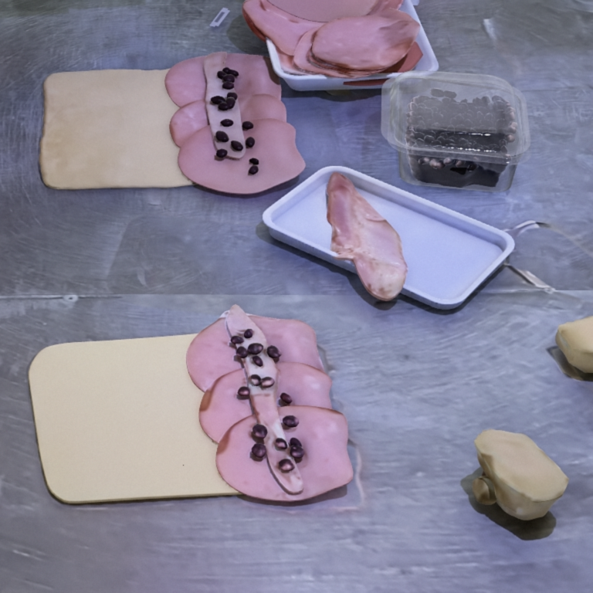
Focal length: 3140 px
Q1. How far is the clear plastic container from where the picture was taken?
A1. 3.02 metres from the camera.

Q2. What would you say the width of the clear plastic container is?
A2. 0.15 metres, roughly.

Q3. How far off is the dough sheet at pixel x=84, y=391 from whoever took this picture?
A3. It's roughly 2.75 metres from the lens.

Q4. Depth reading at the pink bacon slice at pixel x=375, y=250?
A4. Depth: 2.93 metres.

